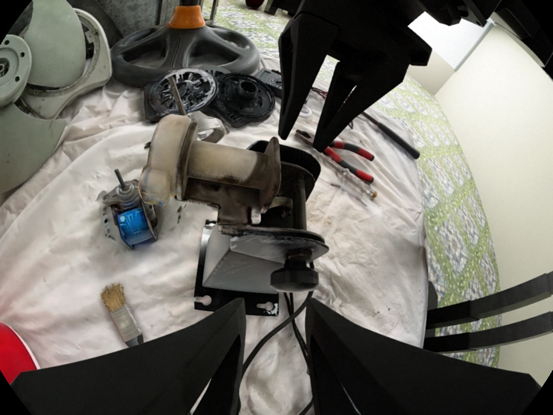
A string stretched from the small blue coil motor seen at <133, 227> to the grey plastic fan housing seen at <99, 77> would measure three hundred forty-six millimetres.
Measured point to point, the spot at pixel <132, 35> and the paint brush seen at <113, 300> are six hundred forty-three millimetres apart.
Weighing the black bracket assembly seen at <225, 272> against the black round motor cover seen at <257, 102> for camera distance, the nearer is the black bracket assembly.
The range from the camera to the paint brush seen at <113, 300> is one hundred seventy-five millimetres.
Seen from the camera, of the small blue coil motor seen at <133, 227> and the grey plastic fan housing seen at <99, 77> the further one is the grey plastic fan housing.
